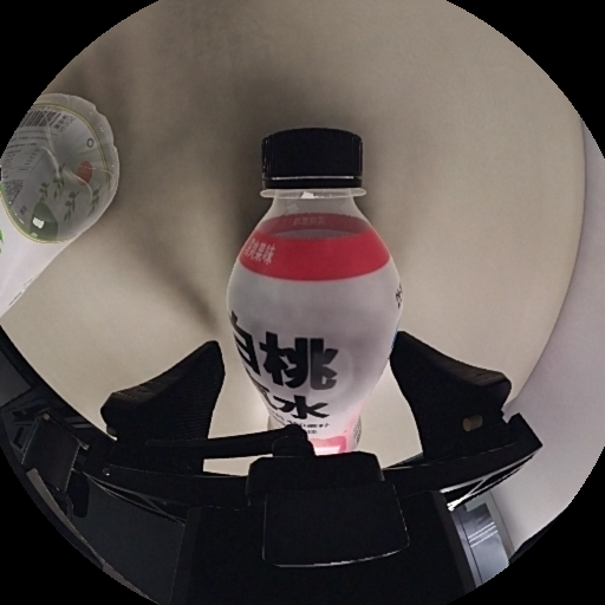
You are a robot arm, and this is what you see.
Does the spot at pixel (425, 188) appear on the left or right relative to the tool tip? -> Right.
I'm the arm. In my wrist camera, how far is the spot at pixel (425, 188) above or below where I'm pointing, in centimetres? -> Up 9.0cm.
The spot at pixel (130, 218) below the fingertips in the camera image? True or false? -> False.
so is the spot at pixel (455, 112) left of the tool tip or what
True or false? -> False.
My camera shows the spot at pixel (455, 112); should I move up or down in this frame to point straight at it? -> Up.
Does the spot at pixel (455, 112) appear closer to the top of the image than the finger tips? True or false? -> True.
